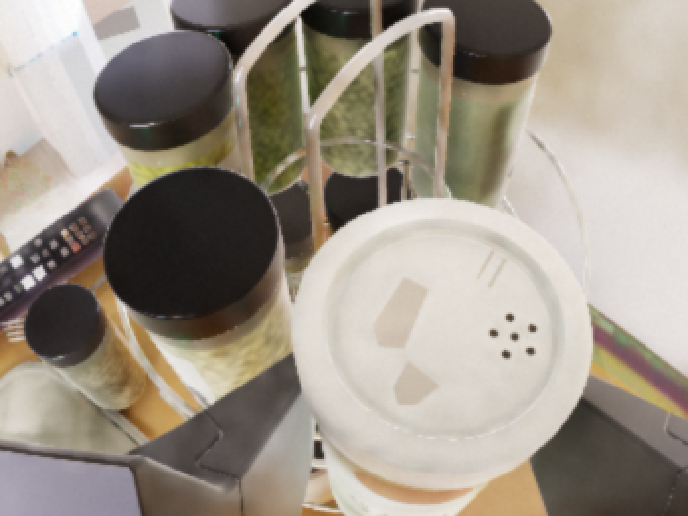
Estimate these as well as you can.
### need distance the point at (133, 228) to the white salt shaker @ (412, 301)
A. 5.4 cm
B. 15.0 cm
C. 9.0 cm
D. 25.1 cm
C. 9.0 cm

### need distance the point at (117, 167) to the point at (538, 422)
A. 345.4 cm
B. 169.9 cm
B. 169.9 cm

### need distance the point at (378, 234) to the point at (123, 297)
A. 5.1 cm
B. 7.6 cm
B. 7.6 cm

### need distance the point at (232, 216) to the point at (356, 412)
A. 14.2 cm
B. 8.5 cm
B. 8.5 cm

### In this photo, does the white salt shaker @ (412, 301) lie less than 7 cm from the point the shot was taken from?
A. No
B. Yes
A. No

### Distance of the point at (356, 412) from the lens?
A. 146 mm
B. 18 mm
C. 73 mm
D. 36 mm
C. 73 mm

